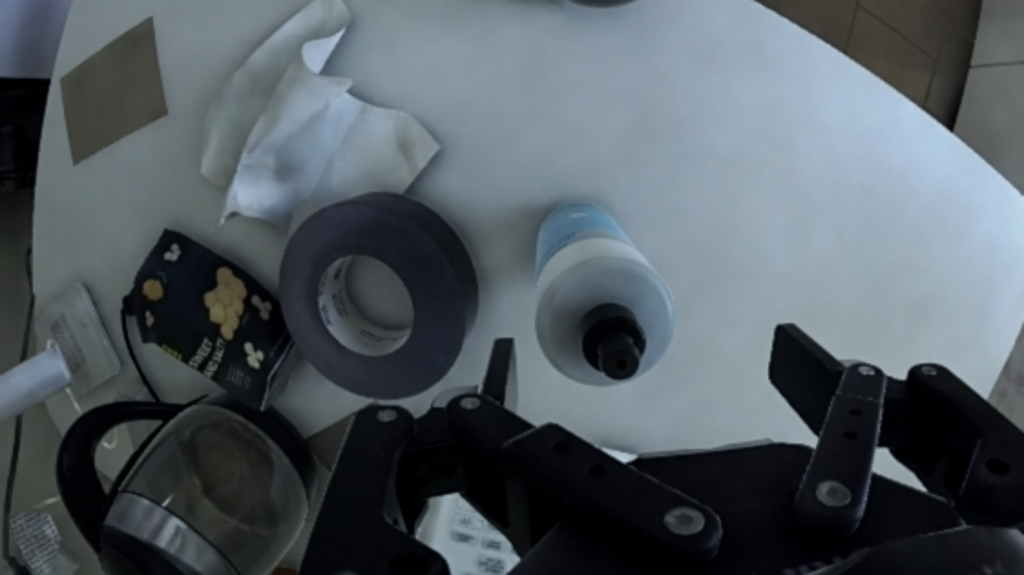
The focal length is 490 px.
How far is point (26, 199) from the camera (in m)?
0.787
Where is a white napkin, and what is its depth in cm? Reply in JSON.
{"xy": [331, 152], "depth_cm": 34.8}
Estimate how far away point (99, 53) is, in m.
0.308
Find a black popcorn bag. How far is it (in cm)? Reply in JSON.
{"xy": [212, 329], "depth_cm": 31.7}
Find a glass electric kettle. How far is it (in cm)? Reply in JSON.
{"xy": [216, 512], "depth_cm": 25.8}
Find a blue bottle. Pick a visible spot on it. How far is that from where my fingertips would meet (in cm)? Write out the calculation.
Where the fingertips would meet: at (642, 343), depth ≈ 16.6 cm
Blue bottle: at (572, 263), depth ≈ 20.8 cm
Ahead = object depth − fingertip depth = 20.8 − 16.6 = 4.2 cm
Right of the fingertips ≈ -2.5 cm
Down from the fingertips ≈ -2.5 cm
Distance = √(ahead² + right² + down²) = √(4.2² + (-2.5)² + (-2.5)²) = 5.5 cm
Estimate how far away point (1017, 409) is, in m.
0.651
